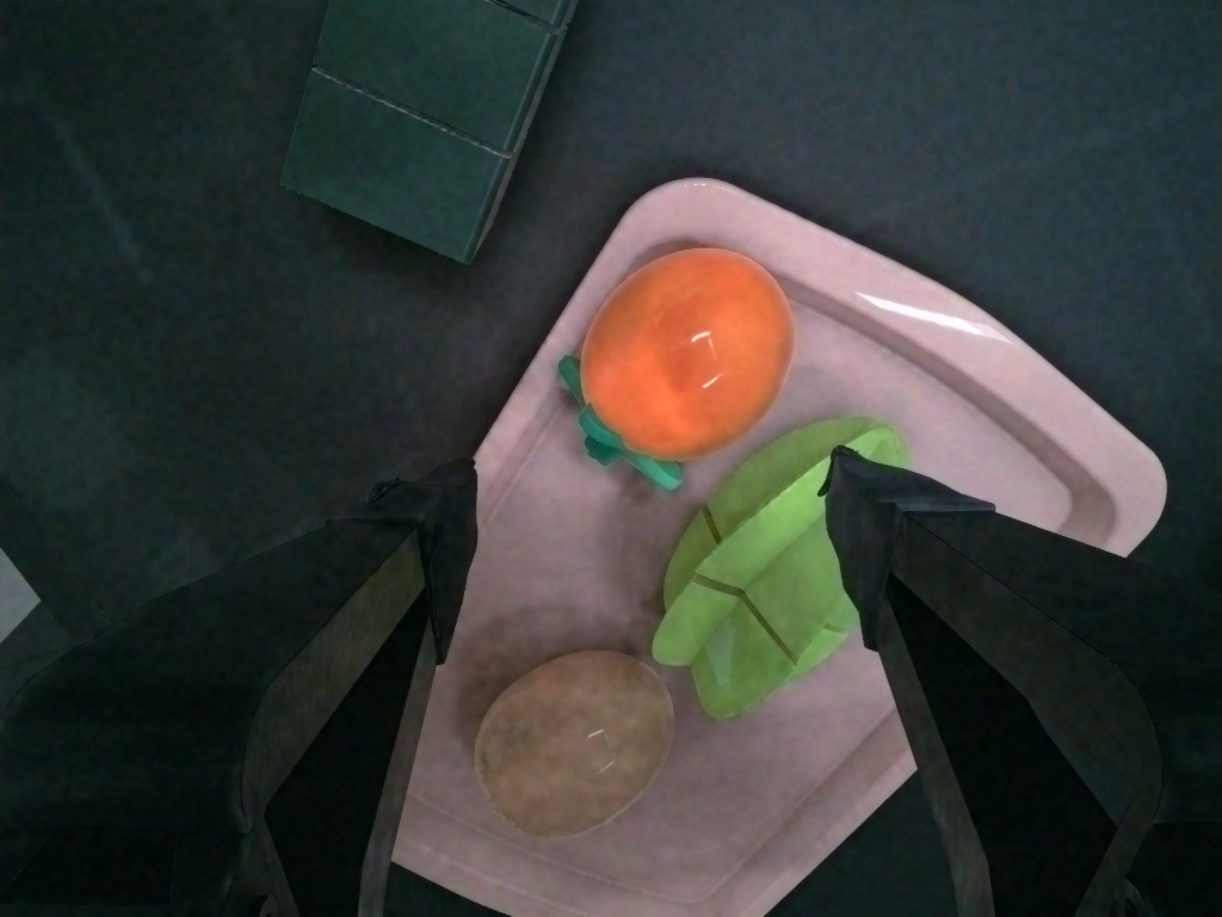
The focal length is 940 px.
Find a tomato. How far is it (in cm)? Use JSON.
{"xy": [698, 330], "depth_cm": 17.9}
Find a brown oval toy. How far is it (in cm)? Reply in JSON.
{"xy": [593, 761], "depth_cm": 22.4}
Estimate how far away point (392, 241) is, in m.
0.212
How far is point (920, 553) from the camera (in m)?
0.112
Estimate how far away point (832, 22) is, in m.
0.190
